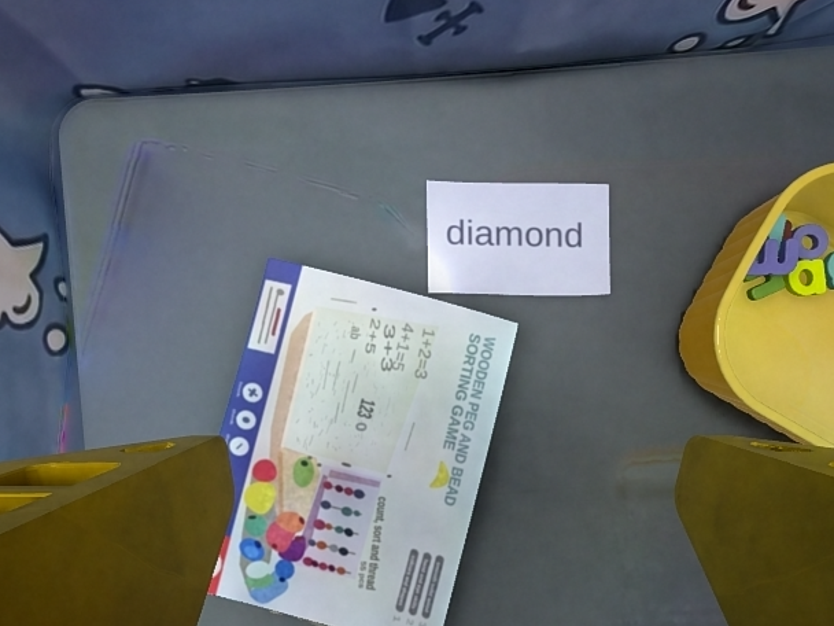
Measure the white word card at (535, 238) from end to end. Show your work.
True size: about 12.3 cm
Edge pixels: (428, 236), (608, 240)
Size in the image = sqrt((608 - 428)^2 + (240 - 236)^2) = 180 px
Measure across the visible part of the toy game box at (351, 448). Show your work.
True size: about 21.4 cm
Edge pixels: (307, 623), (392, 288)
Size in the image = sqrt((392 - 307)^2 + (623 - 288)^2) = 346 px
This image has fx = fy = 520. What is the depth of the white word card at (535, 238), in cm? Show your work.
Depth = focal length * true size / size in the image = 520 * 12.3 / 180 = 35.5 cm
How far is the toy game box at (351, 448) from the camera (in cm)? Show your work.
Depth = focal length * true size / size in the image = 520 * 21.4 / 346 = 32.2 cm
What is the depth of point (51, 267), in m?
0.355
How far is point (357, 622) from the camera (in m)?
0.320
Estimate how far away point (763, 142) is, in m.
0.356
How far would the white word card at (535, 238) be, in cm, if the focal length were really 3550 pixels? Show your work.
Depth = focal length * true size / size in the image = 3550 * 12.3 / 180 = 242.6 cm
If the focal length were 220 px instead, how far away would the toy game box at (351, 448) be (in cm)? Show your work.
Depth = focal length * true size / size in the image = 220 * 21.4 / 346 = 13.6 cm
